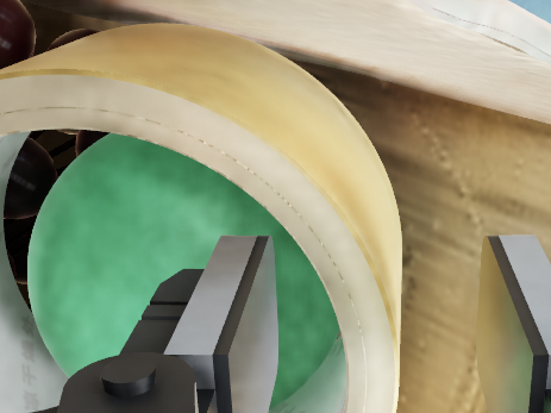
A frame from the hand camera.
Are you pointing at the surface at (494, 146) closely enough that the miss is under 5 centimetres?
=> Yes
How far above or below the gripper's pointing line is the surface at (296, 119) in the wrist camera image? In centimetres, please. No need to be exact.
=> Up: 2 centimetres
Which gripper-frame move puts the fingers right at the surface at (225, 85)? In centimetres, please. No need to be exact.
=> Left: 2 centimetres; up: 3 centimetres; forward: 2 centimetres
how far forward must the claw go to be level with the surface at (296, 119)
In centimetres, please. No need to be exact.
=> Around 2 centimetres
